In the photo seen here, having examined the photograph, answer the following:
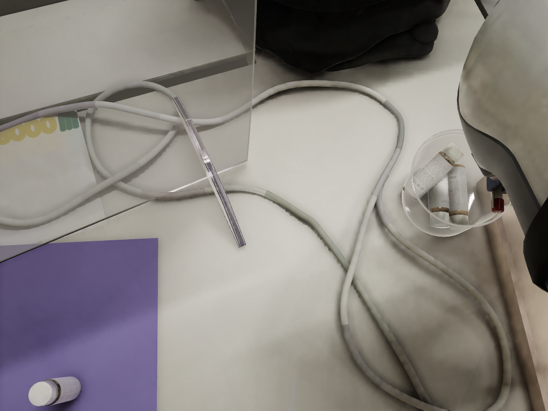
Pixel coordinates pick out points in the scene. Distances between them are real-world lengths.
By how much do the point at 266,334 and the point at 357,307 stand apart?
0.11 m

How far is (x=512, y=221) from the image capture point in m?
0.59

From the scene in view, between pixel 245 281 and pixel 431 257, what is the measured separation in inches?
8.36

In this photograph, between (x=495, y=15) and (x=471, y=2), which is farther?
(x=471, y=2)

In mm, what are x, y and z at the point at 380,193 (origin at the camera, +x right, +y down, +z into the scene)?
(129, -14, 582)

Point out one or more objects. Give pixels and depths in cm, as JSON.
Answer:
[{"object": "light grey cable", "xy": [398, 348], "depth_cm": 53.1}, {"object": "small bottle", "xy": [460, 197], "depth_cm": 57.0}]

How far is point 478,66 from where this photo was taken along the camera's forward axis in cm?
20.1

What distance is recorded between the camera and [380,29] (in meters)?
0.62

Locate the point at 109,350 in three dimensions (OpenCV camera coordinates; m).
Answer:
(-0.178, 0.157, 0.522)

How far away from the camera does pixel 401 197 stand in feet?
1.95

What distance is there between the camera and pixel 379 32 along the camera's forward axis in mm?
620

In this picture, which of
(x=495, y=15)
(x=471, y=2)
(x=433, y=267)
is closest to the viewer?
(x=495, y=15)

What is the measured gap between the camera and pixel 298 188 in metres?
0.59

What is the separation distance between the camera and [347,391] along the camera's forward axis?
0.52 metres

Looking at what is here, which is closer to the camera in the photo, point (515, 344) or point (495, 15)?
point (495, 15)

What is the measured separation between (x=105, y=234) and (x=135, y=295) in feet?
0.27

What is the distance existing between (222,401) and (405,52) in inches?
19.28

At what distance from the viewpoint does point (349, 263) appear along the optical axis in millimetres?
567
